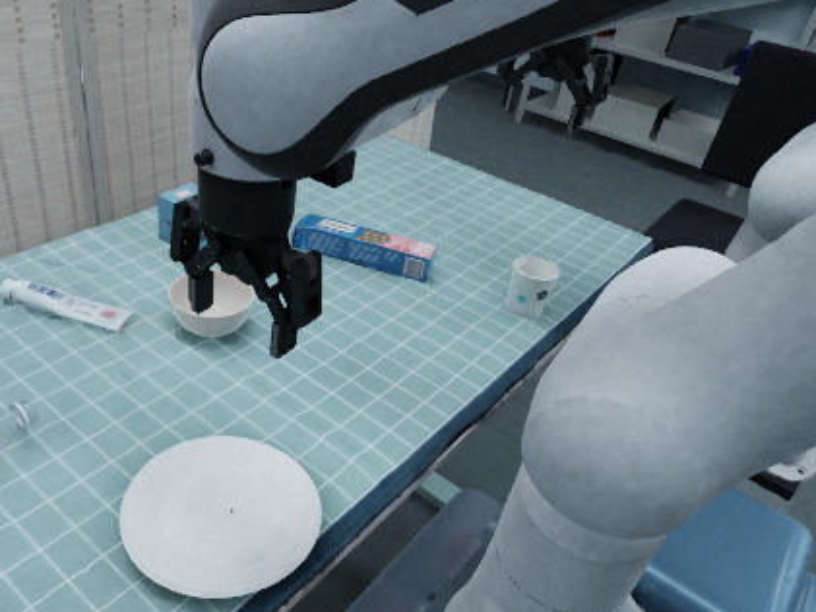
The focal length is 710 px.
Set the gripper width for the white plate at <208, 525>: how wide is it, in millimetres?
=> 204
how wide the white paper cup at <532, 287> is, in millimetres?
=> 61
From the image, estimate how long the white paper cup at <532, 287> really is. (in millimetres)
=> 100
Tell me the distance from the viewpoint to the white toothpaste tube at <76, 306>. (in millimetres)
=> 994
